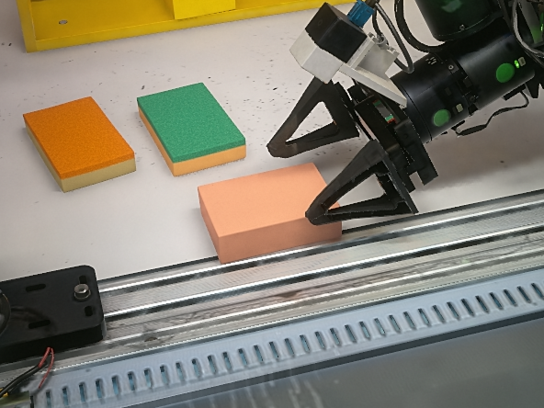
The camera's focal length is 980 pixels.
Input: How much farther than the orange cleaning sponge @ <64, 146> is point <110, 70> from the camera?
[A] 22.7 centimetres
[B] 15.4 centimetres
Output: B
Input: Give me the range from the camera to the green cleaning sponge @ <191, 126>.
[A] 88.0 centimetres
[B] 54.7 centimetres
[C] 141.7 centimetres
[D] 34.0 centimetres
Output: A
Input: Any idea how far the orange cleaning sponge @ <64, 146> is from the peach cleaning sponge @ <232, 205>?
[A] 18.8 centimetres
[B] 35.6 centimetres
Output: A
